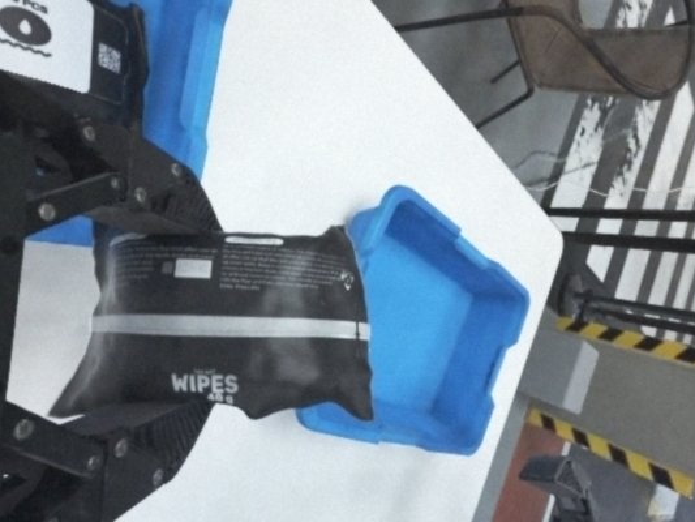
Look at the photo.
The depth of the chair at <625, 59> is 122.5 cm.
The depth of the spot at pixel <47, 315> is 27.1 cm.
The depth of the black packet at <275, 304> is 15.2 cm.
The depth of the spot at pixel <273, 484> is 40.7 cm.
The depth of the spot at pixel <11, 339> is 6.7 cm.
The depth of the spot at pixel <496, 161> is 57.3 cm.
The distance from the camera to the spot at pixel <321, 0> comes out to 36.4 cm.
